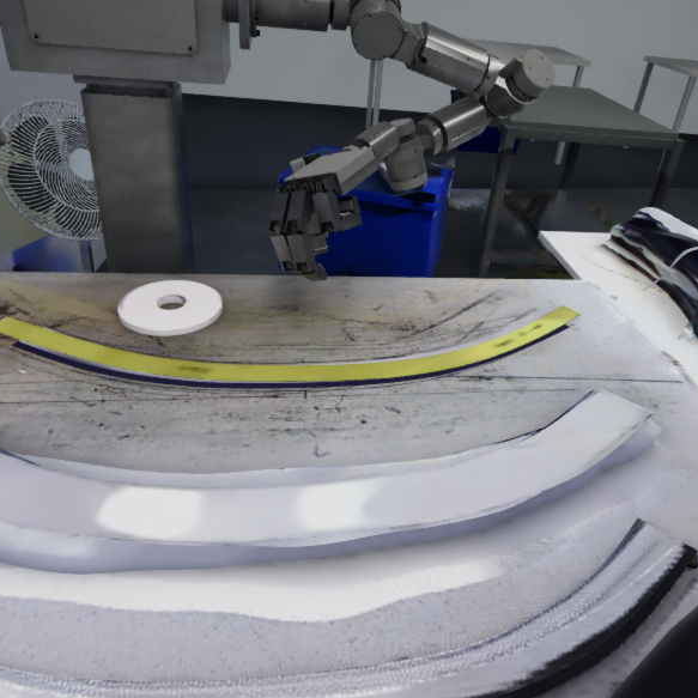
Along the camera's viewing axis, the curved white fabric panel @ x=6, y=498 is 55 centimeters out.
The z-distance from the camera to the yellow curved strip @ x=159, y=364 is 79 centimeters.
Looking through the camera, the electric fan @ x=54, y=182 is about 147 centimeters away.
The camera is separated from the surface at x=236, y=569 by 55 centimeters.
